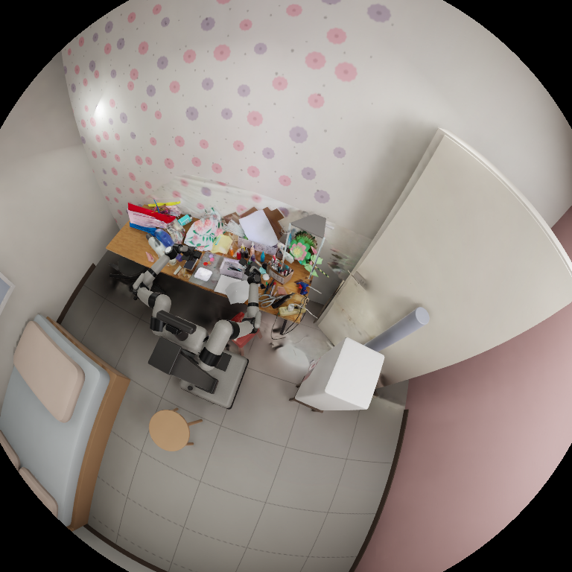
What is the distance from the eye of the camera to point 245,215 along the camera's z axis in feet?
5.446

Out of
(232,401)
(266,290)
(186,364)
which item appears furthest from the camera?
(232,401)

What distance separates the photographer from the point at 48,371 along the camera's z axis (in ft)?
3.288

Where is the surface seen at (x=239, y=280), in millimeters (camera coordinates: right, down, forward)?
(-333, -40, 1584)

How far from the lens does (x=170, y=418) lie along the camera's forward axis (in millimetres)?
1252

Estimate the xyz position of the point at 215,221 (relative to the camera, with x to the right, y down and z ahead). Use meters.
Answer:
(-0.589, -0.539, 1.766)

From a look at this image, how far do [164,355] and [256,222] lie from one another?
117.4 centimetres

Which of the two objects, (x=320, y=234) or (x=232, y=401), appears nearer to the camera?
(x=320, y=234)

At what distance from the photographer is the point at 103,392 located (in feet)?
4.213

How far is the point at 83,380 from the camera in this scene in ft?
3.766

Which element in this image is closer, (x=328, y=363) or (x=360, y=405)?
(x=360, y=405)

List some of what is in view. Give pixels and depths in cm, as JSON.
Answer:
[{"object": "stool", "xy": [175, 432], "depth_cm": 121.0}, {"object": "pink green flower", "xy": [299, 249], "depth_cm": 162.2}, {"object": "rack", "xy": [314, 223], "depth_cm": 136.9}]

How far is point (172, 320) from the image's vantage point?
789 millimetres

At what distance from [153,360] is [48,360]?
153.3cm

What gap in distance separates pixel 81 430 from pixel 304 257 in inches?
90.95

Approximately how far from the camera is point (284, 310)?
1.490 meters

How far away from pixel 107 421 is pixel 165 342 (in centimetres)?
158.7

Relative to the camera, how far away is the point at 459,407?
1.217 metres
